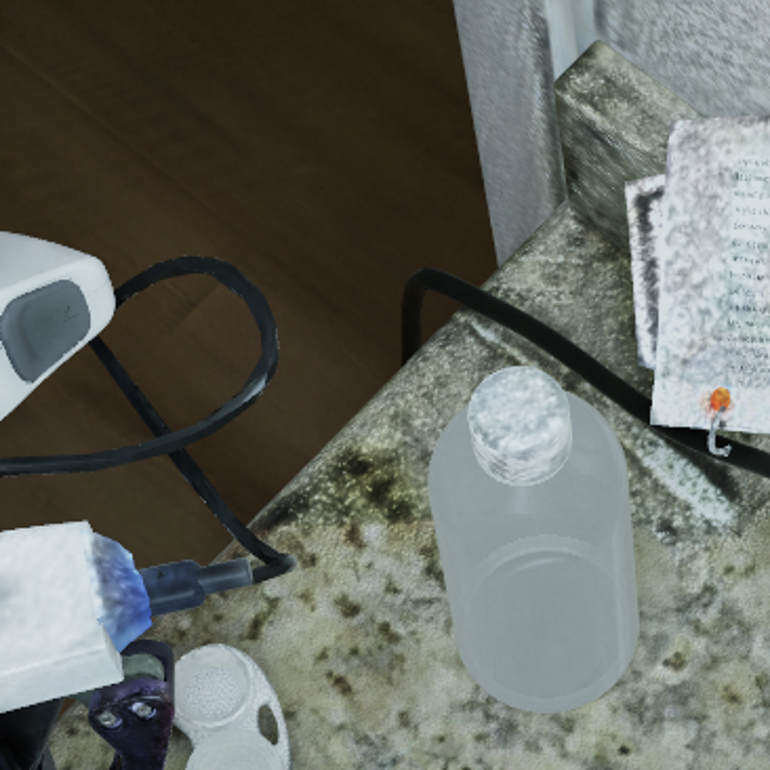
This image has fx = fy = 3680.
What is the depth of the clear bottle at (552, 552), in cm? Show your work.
Actual size ≈ 5.7 cm
Endpoints: (442, 567), (632, 542)
Apparent size = √((632 − 442)² + (567 − 542)²) = 192 px
Distance from the camera = focal length × actual size ÷ apparent size = 3680 × 5.7 ÷ 192 = 109.2 cm
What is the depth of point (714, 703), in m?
1.150
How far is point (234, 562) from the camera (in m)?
0.904
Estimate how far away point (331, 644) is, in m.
1.168
